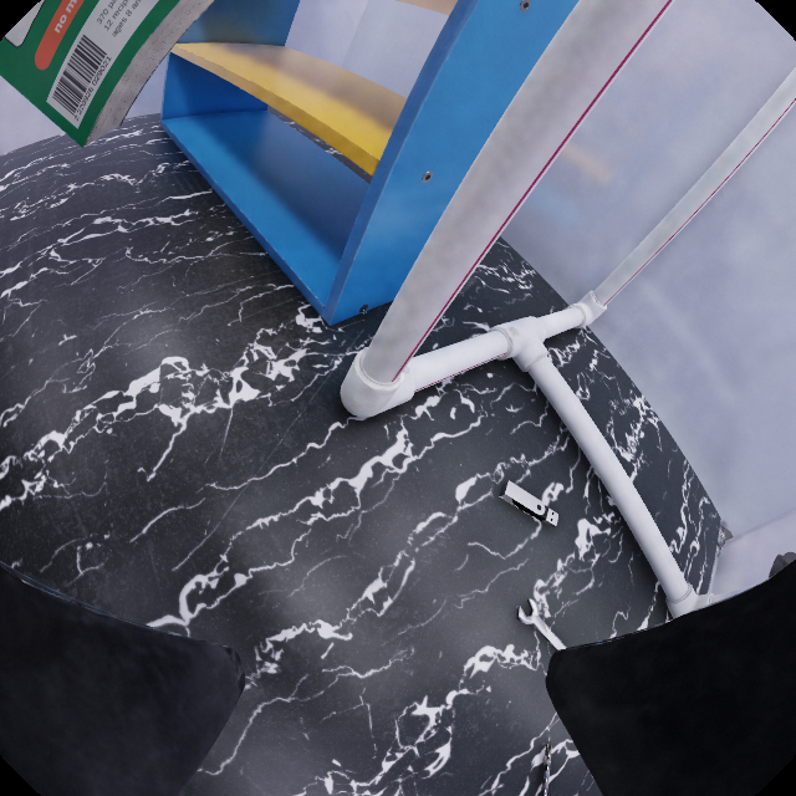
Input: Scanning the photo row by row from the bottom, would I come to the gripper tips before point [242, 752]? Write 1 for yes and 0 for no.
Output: 0
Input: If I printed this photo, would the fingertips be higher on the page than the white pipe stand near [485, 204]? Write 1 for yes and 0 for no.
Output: 0
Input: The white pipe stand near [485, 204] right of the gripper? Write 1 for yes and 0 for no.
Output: 1
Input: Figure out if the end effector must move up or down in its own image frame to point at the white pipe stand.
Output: up
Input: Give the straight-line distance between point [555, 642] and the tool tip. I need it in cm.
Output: 23.0 centimeters
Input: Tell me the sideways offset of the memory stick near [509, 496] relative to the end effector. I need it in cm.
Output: 8.6 centimeters right
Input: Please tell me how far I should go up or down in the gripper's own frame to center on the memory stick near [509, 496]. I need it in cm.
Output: 2.4 centimeters down
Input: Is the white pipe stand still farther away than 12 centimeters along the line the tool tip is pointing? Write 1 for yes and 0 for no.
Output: 0
